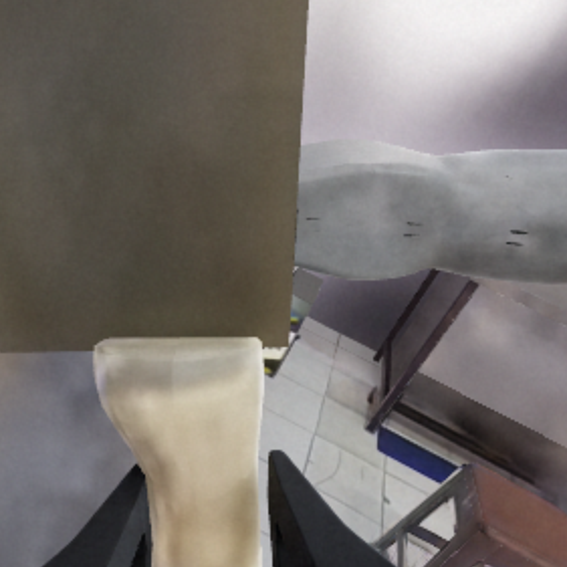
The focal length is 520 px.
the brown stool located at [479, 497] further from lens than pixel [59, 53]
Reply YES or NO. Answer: YES
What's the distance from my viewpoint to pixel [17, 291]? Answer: The depth is 88 mm.
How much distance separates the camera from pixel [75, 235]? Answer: Approximately 86 mm.
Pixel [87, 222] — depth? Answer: About 86 mm from the camera.
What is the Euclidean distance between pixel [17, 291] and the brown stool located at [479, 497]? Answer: Around 1362 mm.
